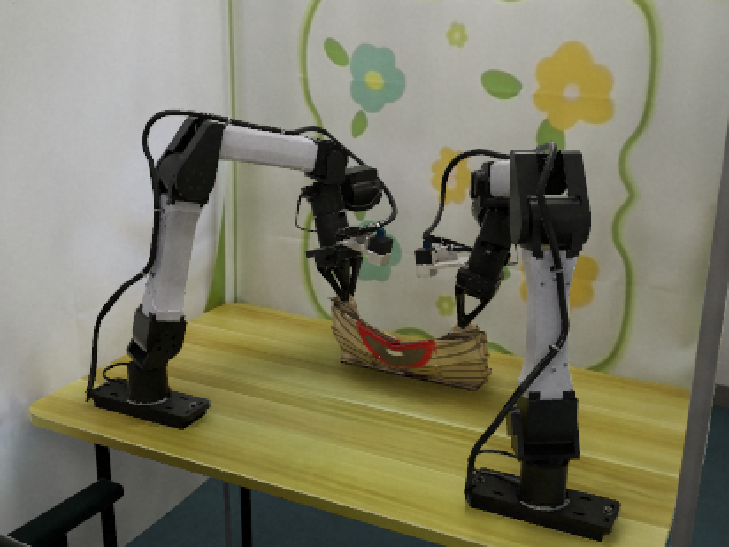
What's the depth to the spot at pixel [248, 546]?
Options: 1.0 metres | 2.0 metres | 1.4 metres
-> 2.0 metres
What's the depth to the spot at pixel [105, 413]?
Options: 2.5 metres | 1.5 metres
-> 1.5 metres
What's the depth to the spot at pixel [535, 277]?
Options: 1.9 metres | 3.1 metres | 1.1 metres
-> 1.1 metres
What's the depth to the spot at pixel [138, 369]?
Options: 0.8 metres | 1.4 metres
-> 1.4 metres
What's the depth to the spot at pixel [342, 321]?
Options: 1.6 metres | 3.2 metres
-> 1.6 metres
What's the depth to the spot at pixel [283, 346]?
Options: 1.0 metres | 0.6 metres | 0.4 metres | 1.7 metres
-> 1.7 metres
